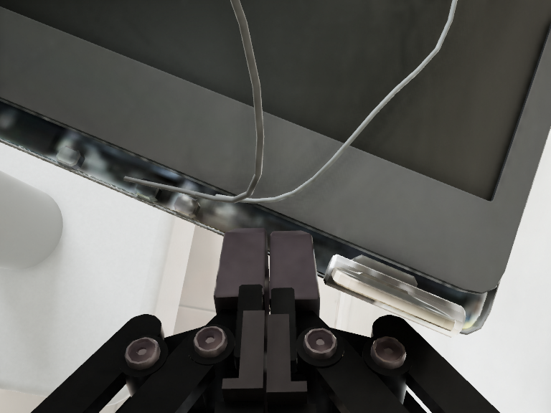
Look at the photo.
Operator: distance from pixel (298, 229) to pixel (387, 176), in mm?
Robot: 23 millimetres
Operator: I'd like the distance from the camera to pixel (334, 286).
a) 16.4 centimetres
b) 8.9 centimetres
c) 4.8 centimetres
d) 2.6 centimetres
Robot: b)
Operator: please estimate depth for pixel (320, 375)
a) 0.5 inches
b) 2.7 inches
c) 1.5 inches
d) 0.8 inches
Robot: b)
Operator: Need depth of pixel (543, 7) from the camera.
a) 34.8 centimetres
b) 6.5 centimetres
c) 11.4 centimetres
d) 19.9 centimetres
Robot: c)
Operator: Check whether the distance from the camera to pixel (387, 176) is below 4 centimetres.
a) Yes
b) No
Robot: b)
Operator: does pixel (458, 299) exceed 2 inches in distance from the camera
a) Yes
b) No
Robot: a)
